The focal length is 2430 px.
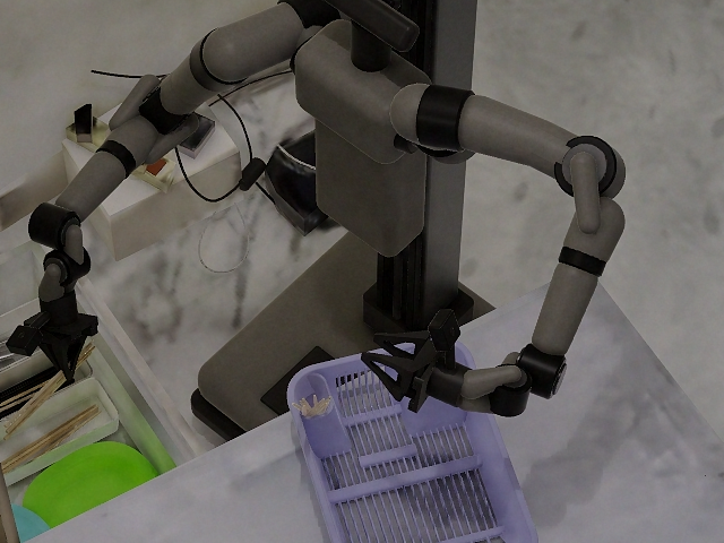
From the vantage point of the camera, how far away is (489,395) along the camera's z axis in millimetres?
3284

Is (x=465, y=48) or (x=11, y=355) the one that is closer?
(x=465, y=48)

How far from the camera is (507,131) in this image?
10.991ft

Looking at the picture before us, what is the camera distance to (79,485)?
391.5cm

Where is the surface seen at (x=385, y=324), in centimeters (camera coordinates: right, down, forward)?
(4.1, 9.2, 426.5)

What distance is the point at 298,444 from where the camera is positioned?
3547 mm

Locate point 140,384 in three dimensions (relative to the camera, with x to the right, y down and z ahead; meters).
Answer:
(-0.350, 0.178, 3.858)

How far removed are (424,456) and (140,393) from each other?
1.810 ft

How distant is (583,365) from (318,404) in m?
0.46

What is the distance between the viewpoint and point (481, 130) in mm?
3361

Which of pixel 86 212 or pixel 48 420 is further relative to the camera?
pixel 48 420

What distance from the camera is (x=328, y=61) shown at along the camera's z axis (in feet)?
11.63

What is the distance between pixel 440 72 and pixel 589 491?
2.180 ft

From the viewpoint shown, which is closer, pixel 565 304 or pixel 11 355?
pixel 565 304

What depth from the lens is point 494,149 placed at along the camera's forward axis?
11.046 ft

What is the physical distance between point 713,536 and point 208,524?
28.30 inches

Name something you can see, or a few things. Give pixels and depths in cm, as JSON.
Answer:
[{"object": "cream square box", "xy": [166, 178], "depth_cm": 452.0}, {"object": "purple dish rack", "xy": [480, 432], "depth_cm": 351.8}]

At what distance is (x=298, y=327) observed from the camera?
431.9 cm
